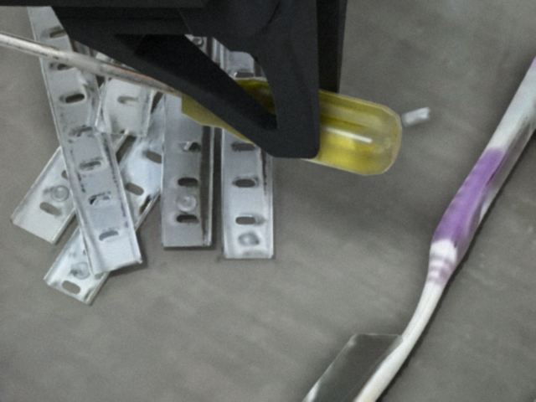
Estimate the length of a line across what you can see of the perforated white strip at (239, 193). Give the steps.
True size ≈ 1.6 cm
Edge pixels: (221, 193), (272, 193)
Size in the image = 272 − 221 = 51 px
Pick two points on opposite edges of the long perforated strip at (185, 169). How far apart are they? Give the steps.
True size ≈ 1.6 cm
Edge pixels: (161, 169), (212, 170)
Size in the image = √((212 − 161)² + (170 − 169)²) = 51 px
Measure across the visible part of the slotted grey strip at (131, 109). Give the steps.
True size ≈ 1.7 cm
Edge pixels: (99, 103), (150, 113)
Size in the image = √((150 − 99)² + (113 − 103)²) = 52 px
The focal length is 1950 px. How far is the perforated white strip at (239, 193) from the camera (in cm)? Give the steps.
Depth = focal length × true size ÷ size in the image = 1950 × 1.6 ÷ 51 = 61.2 cm
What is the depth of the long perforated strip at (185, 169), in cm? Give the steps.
Depth = focal length × true size ÷ size in the image = 1950 × 1.6 ÷ 51 = 61.2 cm
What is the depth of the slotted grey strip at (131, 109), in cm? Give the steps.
Depth = focal length × true size ÷ size in the image = 1950 × 1.7 ÷ 52 = 63.8 cm
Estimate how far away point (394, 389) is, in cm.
59.1
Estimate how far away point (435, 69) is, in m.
0.639
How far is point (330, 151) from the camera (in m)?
0.535
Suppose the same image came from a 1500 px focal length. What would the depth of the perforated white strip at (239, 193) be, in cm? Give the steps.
Depth = focal length × true size ÷ size in the image = 1500 × 1.6 ÷ 51 = 47.1 cm
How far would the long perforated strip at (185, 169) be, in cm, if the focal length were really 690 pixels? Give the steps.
Depth = focal length × true size ÷ size in the image = 690 × 1.6 ÷ 51 = 21.6 cm
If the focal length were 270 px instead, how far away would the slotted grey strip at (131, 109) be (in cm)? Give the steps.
Depth = focal length × true size ÷ size in the image = 270 × 1.7 ÷ 52 = 8.8 cm
